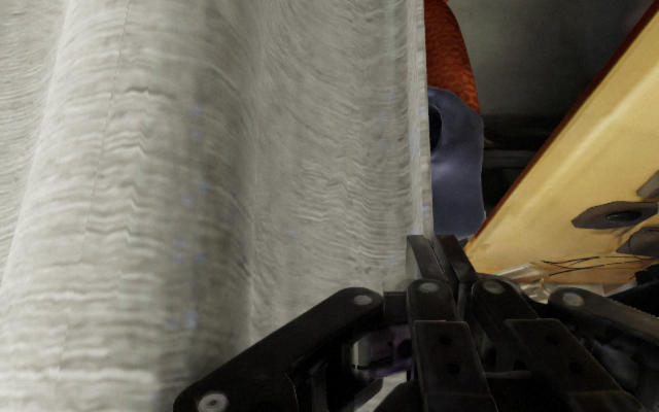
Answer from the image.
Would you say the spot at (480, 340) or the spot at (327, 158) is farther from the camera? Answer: The spot at (327, 158)
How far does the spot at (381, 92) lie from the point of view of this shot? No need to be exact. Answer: 29 centimeters
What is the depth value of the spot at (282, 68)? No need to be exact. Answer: 25 centimeters
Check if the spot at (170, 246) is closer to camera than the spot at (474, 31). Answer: Yes
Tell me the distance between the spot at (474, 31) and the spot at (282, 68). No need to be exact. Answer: 180 centimeters
